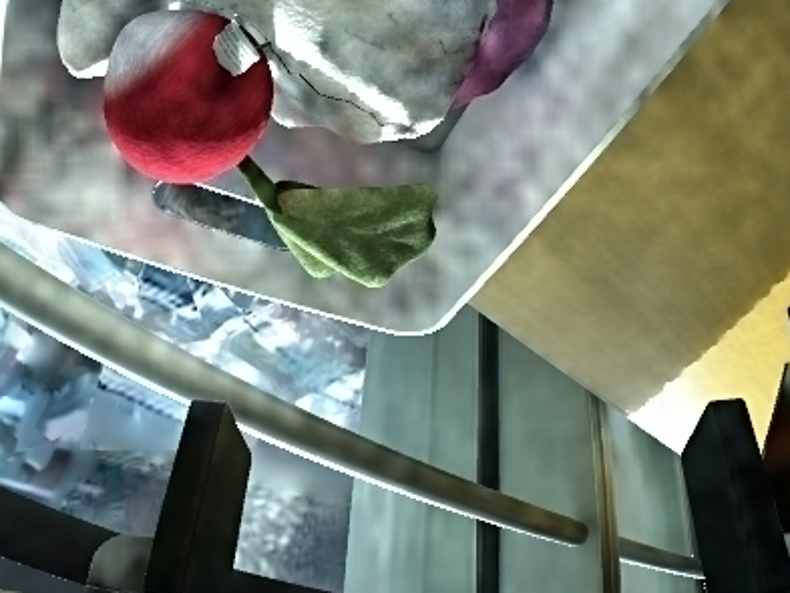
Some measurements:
**Please estimate the fingertips' distance from the red plush radish at (210,81). (Unit: inches) Reply in plain English.**
Approximately 6.2 in.

**lateral delta fingertips to point (344,230)
(Unit: inches) Reply in plain English.**
Around 2.2 in left.

**In this picture, point (35,15) is left of the gripper or right? Reply in plain English.**
For point (35,15), it's left.

**Can you tell me the distance from the gripper's fingers to point (447,284)? (Unit: inches) Reply in plain English.**
approx 10.5 in

**how far forward along the gripper's pointing direction is point (344,230) relative to the finger tips
(Unit: inches) Reply in plain English.**
5.9 in in the pointing direction.

**How far is point (35,15) beyond where the jaws currently end, along the gripper axis? (Unit: inches) Reply in plain English.**
Approximately 8.2 in.

